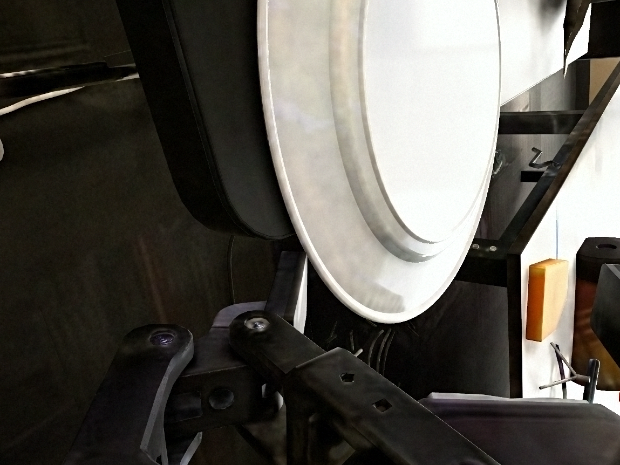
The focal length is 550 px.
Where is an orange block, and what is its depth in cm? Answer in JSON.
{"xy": [545, 311], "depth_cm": 99.5}
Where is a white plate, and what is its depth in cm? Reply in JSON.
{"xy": [366, 91], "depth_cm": 15.8}
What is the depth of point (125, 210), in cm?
93.6
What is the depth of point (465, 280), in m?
1.06
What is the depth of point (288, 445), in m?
0.10
